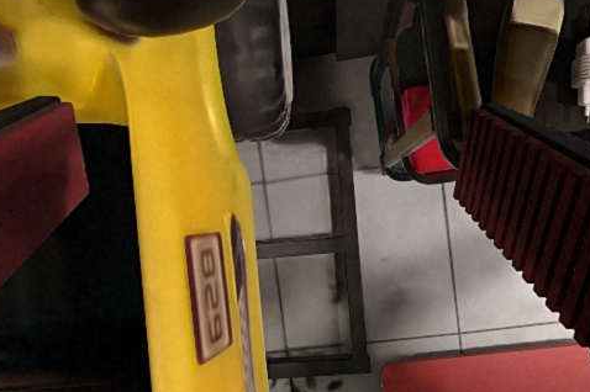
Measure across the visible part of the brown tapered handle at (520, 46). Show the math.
True size ≈ 5.0 cm
Opposite edges: (497, 41), (553, 53)
Size in pixels = √((553 - 497)² + (53 - 41)²) = 57 px
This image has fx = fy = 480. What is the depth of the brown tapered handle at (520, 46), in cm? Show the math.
Distance from the camera = focal length × true size / size in pixels = 480 × 5.0 / 57 = 42.1 cm
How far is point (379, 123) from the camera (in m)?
0.978
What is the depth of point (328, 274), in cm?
111.5
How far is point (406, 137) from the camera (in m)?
0.599
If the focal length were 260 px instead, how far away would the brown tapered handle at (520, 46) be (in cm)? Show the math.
Distance from the camera = focal length × true size / size in pixels = 260 × 5.0 / 57 = 22.8 cm
